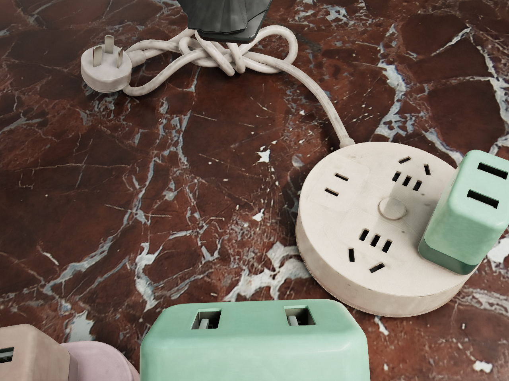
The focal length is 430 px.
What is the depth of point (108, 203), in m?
0.278
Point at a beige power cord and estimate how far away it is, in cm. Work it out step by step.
Pixel: (113, 67)
Edge pixels: (81, 69), (297, 48)
Apparent size = sqrt((297 - 81)**2 + (69 - 48)**2) = 217 px
True size ~ 16.2 cm
Distance from the camera = focal length * true size / apparent size = 430 * 16.2 / 217 = 32.1 cm
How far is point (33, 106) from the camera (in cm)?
33.5
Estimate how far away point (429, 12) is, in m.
0.402
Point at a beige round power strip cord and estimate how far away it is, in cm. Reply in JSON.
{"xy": [340, 127], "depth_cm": 29.0}
